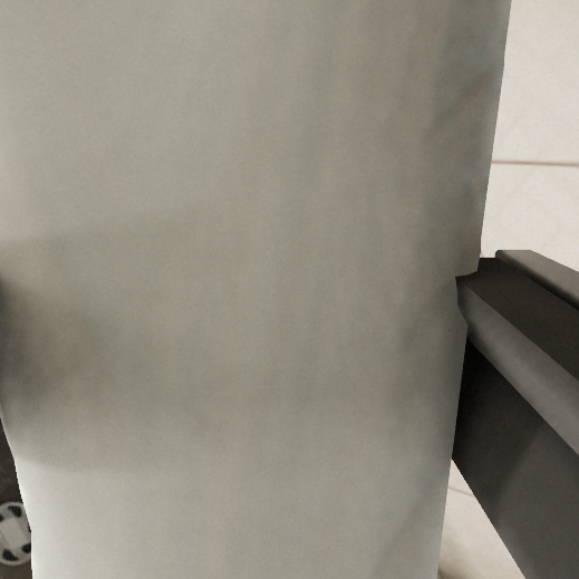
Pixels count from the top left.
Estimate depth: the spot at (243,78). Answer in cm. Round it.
Roughly 10 centimetres.
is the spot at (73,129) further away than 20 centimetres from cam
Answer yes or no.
No.
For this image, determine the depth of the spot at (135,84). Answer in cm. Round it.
Roughly 10 centimetres.
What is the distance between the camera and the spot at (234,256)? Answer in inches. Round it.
Roughly 4 inches.
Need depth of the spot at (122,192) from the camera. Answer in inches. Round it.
Roughly 4 inches.
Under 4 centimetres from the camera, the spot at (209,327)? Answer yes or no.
No.
